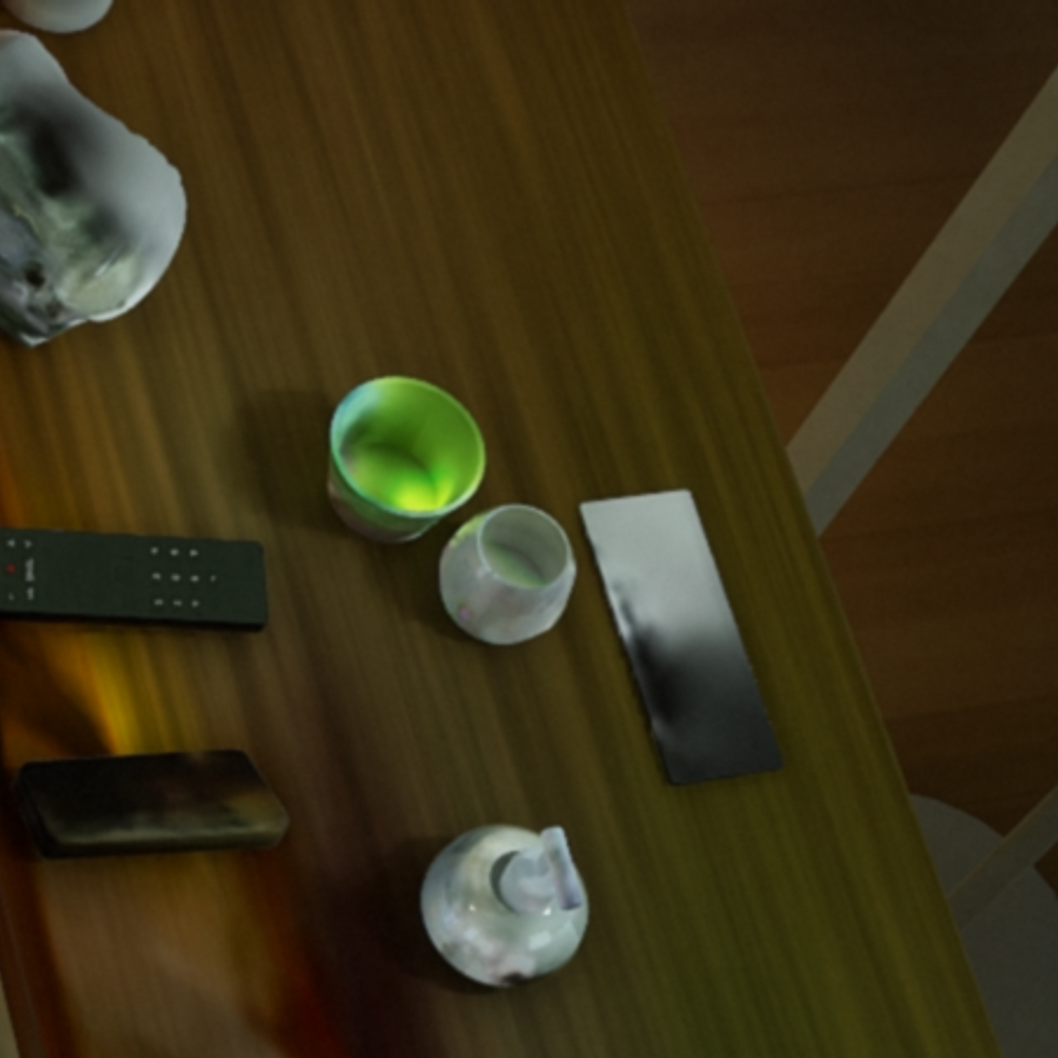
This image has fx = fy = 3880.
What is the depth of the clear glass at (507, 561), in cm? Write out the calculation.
Actual span ≈ 6.7 cm
Edge pixels: (507, 506), (507, 643)
Apparent span = 643 - 506 = 137 px
Depth = focal length · actual span / apparent span = 3880 · 6.7 / 137 = 189.8 cm
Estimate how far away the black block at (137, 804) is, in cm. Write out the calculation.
Actual span ≈ 11.5 cm
Edge pixels: (21, 811), (274, 797)
Apparent span = √((274 - 21)² + (811 - 797)²) = 253 px
Depth = focal length · actual span / apparent span = 3880 · 11.5 / 253 = 176.4 cm
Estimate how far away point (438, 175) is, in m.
1.958
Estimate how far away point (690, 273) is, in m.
1.962
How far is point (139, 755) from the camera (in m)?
1.750
